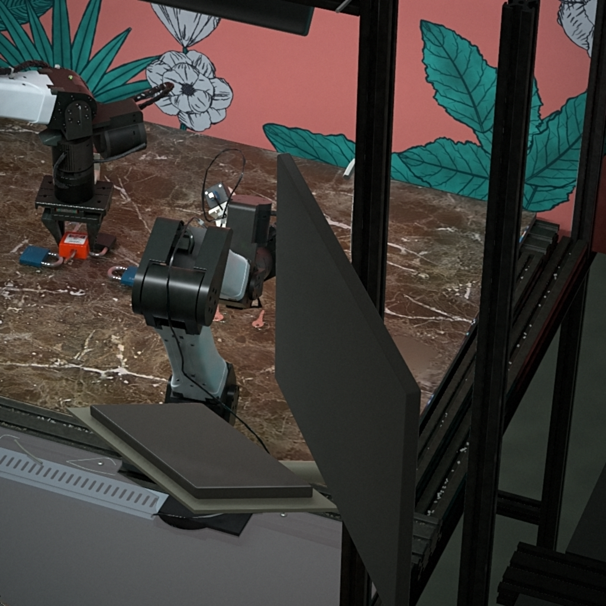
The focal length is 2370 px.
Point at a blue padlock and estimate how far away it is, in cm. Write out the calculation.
Location: (34, 254)
Endpoints: (22, 253), (62, 262)
Span in pixels = sqrt((62 - 22)^2 + (262 - 253)^2) = 41 px
Actual span: about 6.1 cm
Distance = focal length * actual span / span in pixels = 2370 * 6.1 / 41 = 352.6 cm
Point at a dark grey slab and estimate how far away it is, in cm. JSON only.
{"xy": [174, 445], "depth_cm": 254.8}
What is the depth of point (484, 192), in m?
3.65
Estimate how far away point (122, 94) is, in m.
3.81
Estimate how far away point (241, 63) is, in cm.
368.8
